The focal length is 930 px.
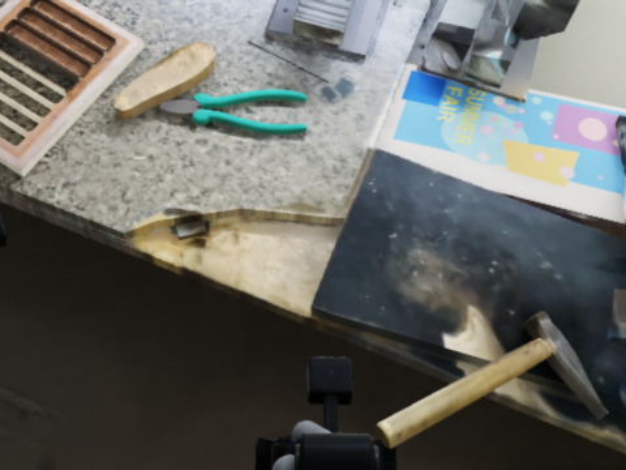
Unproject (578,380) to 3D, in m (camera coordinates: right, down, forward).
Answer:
(0.278, 0.153, 0.989)

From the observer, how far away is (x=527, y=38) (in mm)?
1037

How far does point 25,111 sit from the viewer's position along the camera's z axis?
1.113 m

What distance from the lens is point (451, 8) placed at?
1.251 metres

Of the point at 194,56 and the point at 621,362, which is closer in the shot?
the point at 621,362

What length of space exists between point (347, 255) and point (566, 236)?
0.257 m

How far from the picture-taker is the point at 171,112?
113.0cm

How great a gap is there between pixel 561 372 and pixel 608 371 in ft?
0.191

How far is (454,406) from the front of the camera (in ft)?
3.041

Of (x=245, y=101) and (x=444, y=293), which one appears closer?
(x=444, y=293)

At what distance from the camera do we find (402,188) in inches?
43.44

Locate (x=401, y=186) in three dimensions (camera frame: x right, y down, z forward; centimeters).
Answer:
(10.4, -5.8, 110.5)

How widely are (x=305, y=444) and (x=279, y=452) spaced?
0.063 metres

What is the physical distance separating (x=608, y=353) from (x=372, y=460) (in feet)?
1.423

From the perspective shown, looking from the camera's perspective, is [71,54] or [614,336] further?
[71,54]

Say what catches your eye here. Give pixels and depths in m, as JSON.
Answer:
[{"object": "tan wooden block", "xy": [154, 92], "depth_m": 1.124}, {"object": "hammer", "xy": [560, 353], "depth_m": 0.997}, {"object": "green handled pliers", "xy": [201, 103], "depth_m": 1.135}]

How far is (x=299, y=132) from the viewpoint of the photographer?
113.4 centimetres

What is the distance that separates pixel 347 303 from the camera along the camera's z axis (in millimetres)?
1034
